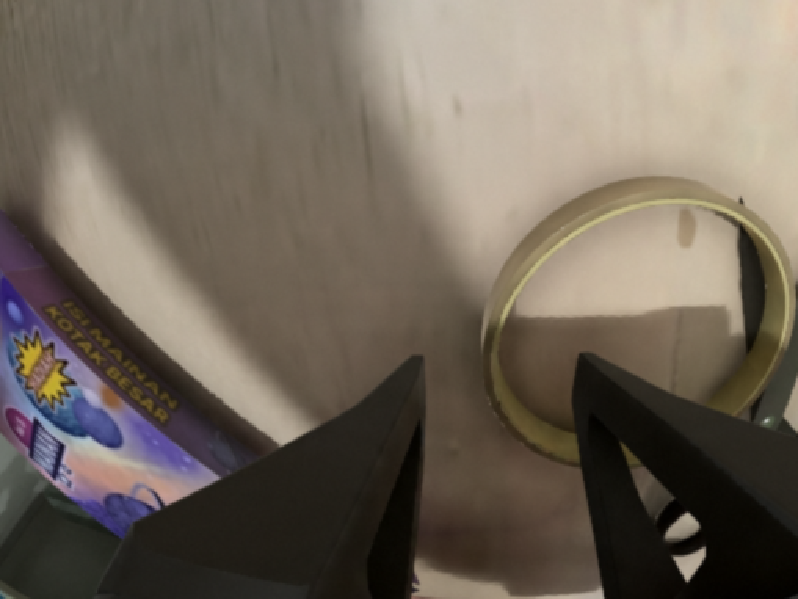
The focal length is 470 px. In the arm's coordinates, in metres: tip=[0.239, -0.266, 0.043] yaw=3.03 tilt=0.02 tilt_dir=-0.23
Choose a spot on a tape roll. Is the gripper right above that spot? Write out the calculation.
Tape roll: pixel (555, 447)
Going straight down, the gripper lands at: (496, 330)
Error right in the image ≈ 0.018 m
Error up in the image ≈ -0.035 m
Image right, in the arm's axes = (cos(yaw), sin(yaw)) = (cos(3.03), sin(3.03)) = (-0.994, 0.111)
Image up, in the arm's axes = (-sin(yaw), cos(yaw)) = (-0.111, -0.994)
Move = error right * image right + error up * image up = 0.018 * (-0.994, 0.111) + (-0.035) * (-0.111, -0.994) = (-0.014, 0.037) m
Target = tip + move = (0.239, -0.266) + (-0.014, 0.037) = (0.225, -0.229) m
Length of the move = sqrt((-0.014)^2 + 0.037^2) = 0.040 m
Lined up (within 0.02 m)? 0.040 >= 0.02, so no
